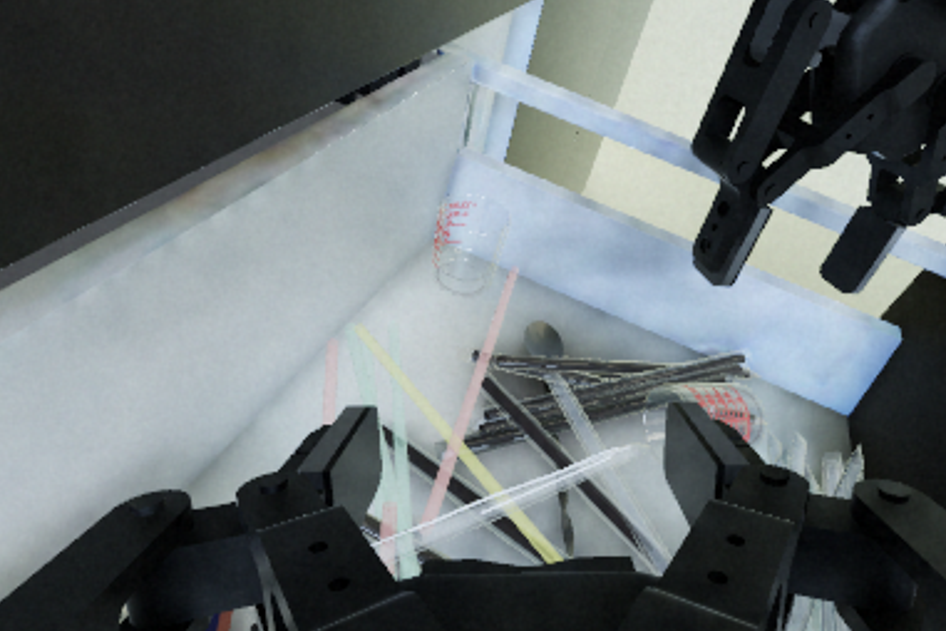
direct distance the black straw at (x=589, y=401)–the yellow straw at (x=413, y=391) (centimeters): 9.5
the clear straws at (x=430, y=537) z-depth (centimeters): 21.4
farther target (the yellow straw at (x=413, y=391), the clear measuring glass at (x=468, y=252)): clear measuring glass
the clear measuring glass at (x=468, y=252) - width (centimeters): 4.1
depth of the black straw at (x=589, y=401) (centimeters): 31.6
